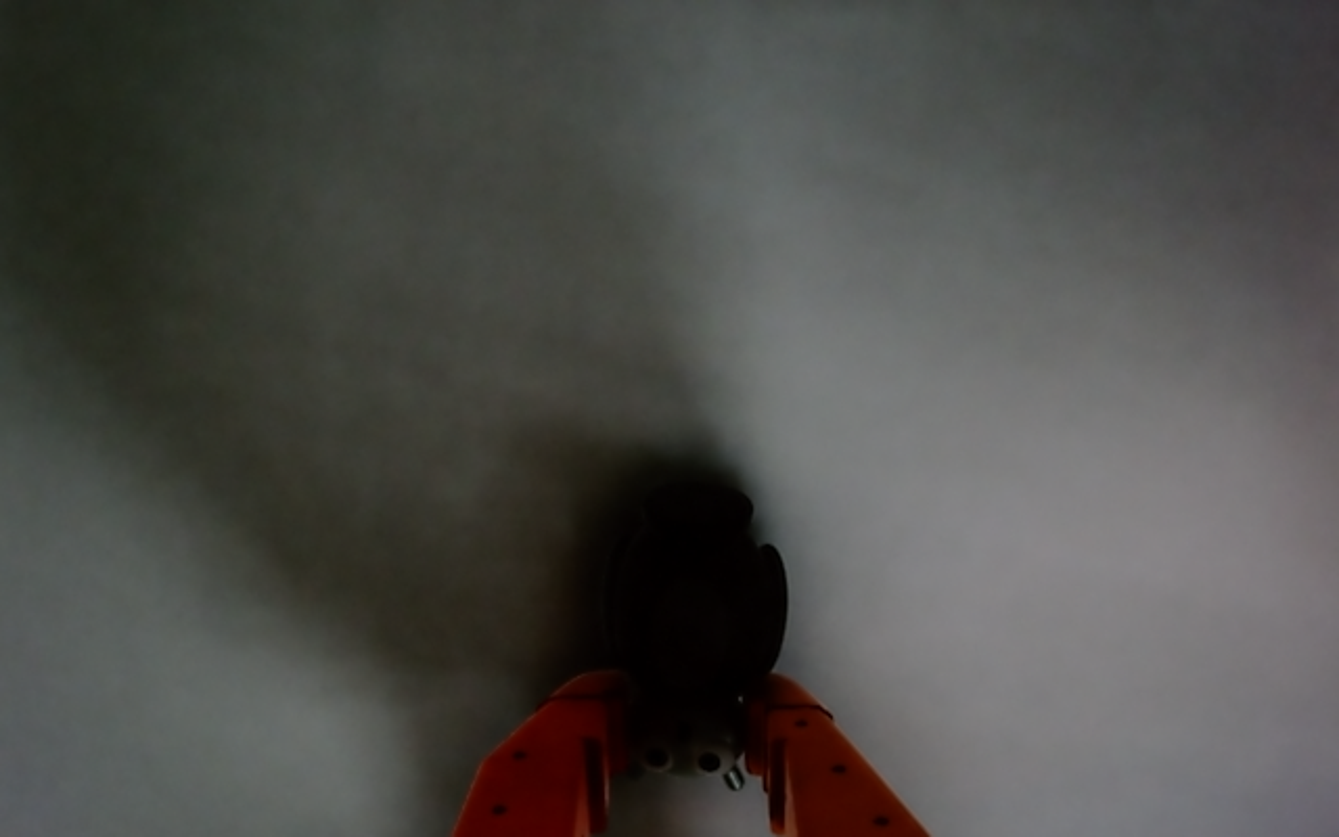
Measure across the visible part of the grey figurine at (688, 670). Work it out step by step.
Real span: about 3.8 cm
Endpoints: (679, 778), (704, 481)
Span in the image = sqrt((704 - 679)^2 + (778 - 481)^2) = 298 px
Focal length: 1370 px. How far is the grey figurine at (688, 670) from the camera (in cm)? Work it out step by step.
Depth = focal length * real span / span in the image = 1370 * 3.8 / 298 = 17.5 cm
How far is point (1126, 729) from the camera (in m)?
0.188
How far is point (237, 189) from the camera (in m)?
0.155
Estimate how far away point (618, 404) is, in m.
0.167
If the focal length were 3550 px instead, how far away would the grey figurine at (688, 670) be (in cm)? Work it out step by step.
Depth = focal length * real span / span in the image = 3550 * 3.8 / 298 = 45.3 cm
